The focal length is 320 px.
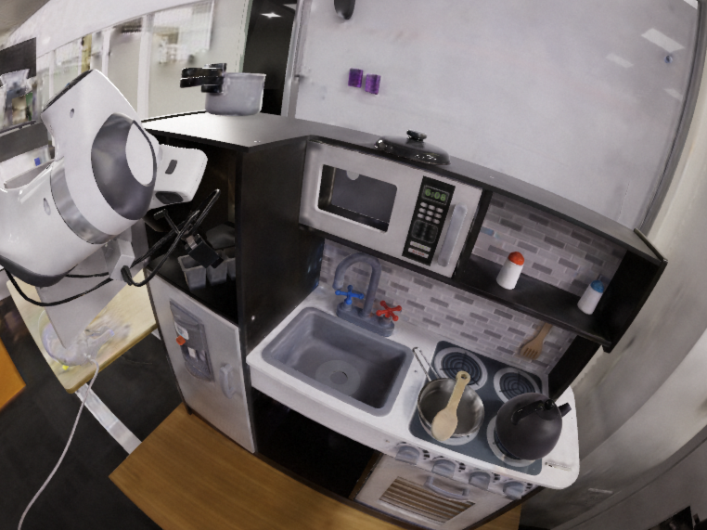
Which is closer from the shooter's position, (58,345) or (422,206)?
(422,206)

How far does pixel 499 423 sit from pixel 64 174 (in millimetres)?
643

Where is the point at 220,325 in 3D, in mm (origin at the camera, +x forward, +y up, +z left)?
(523, -105, 232)

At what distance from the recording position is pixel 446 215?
0.446 m

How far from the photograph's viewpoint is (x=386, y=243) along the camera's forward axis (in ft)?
1.663

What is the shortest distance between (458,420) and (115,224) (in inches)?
22.05

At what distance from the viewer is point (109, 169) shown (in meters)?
0.189

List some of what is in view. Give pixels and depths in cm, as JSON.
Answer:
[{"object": "black lid", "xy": [411, 147], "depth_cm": 41.9}, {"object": "microwave door", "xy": [377, 199], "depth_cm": 49.0}, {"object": "toy kitchen cabinet door", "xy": [208, 390], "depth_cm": 69.5}, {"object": "white shaker", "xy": [504, 276], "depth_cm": 48.1}, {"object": "grey pot", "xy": [218, 98], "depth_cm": 52.5}]

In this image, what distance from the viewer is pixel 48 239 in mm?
183

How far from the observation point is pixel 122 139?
0.658 feet

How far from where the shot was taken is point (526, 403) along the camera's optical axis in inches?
17.37

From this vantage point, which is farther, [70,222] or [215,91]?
[215,91]

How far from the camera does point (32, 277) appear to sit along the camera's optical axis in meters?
0.192

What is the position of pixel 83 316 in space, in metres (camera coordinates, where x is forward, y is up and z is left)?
(0.394, -0.083, 0.442)

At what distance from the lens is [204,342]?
0.574 m

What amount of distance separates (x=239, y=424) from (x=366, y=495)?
363mm

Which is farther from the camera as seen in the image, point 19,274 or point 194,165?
point 194,165

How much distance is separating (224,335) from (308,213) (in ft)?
0.859
